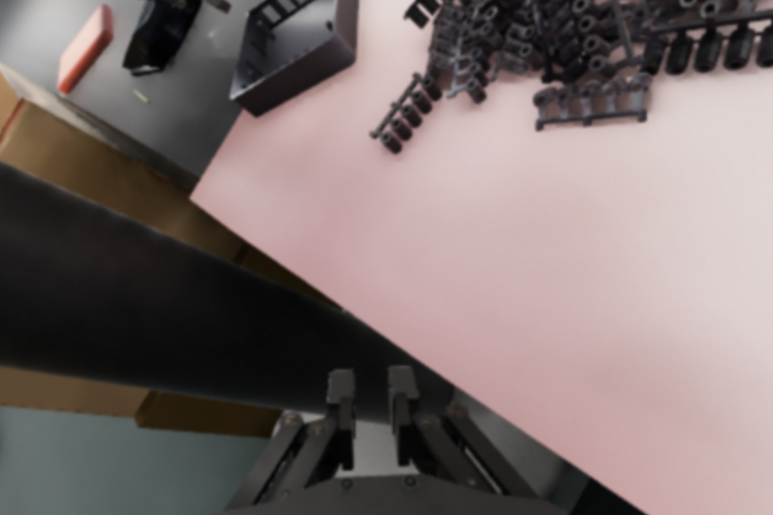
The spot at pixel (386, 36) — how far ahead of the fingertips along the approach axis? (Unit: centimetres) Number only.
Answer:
22.7
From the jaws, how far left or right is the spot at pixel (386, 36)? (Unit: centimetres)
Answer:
right: 2.0
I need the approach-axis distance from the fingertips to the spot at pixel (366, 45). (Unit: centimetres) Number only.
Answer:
23.6
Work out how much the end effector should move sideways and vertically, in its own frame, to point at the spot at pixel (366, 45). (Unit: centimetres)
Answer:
right: 0.6, up: 11.7
